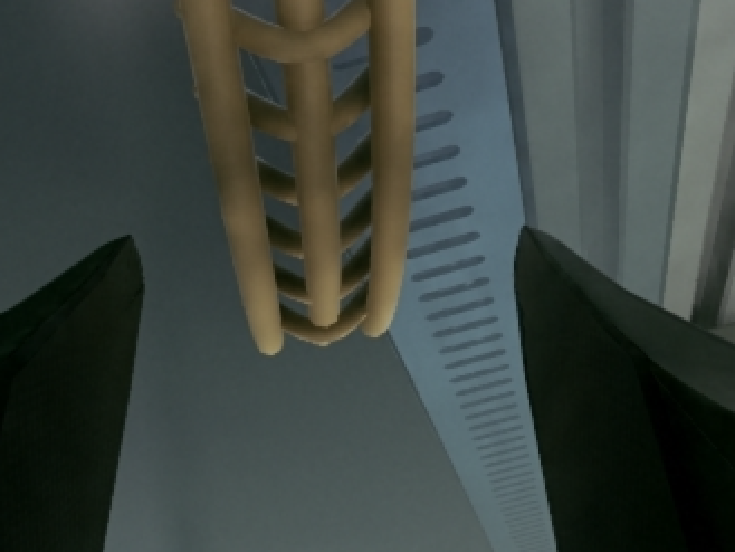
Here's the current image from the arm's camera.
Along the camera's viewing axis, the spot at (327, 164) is 13.3cm out.
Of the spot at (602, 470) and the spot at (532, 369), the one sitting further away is the spot at (532, 369).
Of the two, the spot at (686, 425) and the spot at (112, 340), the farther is the spot at (112, 340).
